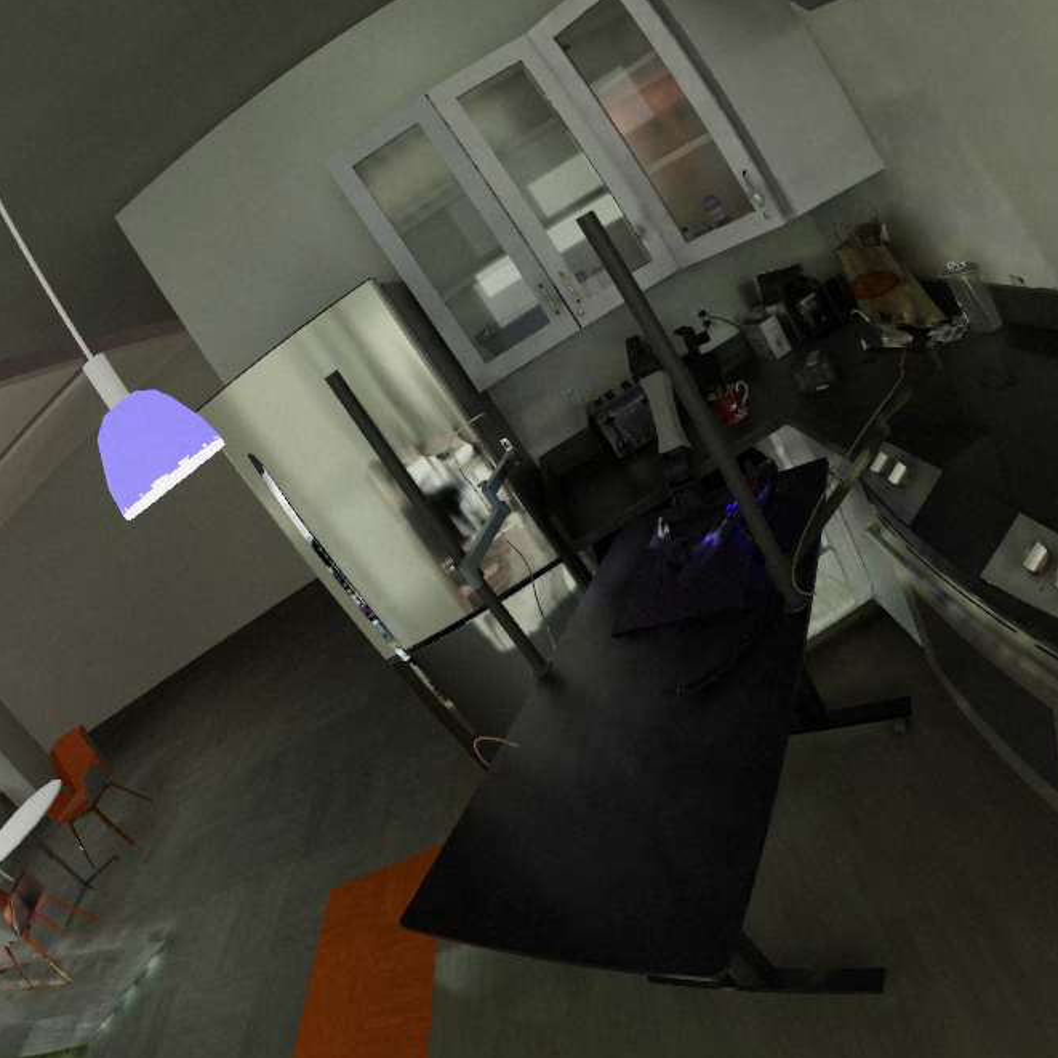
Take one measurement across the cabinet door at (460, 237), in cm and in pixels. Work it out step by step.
Real size ≈ 36.4 cm
Opposite edges: (402, 278), (503, 209)
Size in the image = √((503 − 402)² + (278 − 209)²) = 122 px
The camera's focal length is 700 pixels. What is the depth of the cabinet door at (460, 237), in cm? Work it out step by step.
Depth = focal length × real size / size in the image = 700 × 36.4 / 122 = 208.9 cm
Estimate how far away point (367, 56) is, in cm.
205.1
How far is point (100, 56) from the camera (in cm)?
123.9
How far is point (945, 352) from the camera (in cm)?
157.5
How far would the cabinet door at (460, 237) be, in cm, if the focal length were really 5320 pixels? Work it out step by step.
Depth = focal length × real size / size in the image = 5320 × 36.4 / 122 = 1587.3 cm
